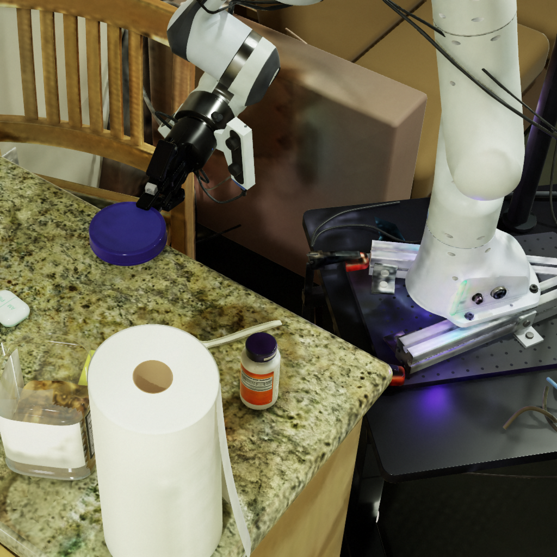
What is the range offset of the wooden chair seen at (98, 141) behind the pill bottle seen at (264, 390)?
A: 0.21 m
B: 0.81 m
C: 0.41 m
B

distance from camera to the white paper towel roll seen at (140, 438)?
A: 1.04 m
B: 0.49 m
A

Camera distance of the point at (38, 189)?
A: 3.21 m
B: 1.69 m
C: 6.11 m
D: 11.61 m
B

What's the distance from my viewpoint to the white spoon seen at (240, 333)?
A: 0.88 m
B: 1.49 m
B

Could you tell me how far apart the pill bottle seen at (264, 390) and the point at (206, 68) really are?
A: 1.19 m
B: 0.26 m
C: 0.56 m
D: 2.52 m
C

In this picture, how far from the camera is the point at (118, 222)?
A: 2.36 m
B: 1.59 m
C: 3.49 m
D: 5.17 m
B

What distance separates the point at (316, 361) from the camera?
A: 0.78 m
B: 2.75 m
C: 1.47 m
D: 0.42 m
C

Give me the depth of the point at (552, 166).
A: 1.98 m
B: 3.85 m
A

